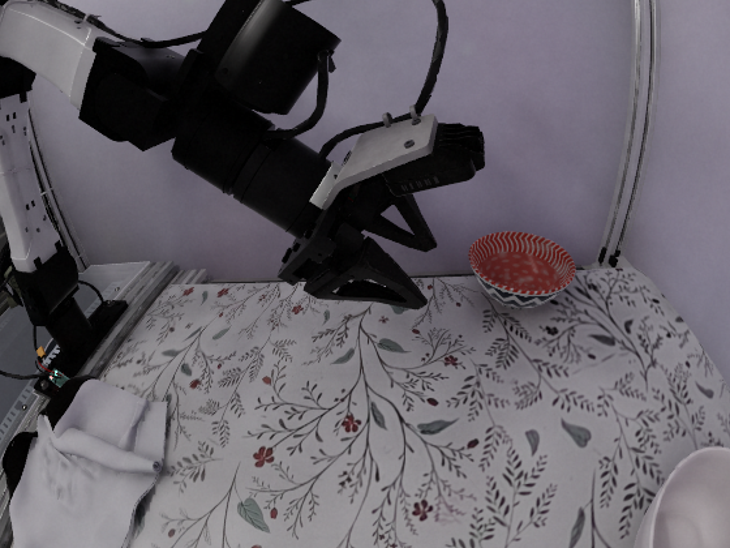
the depth at the white cloth located at (81, 463)?
18.9 cm.
in the picture how much farther away point (292, 290) is than point (313, 543)
24.1 cm.
What's the range from the camera to point (159, 4)?
26.6 cm.
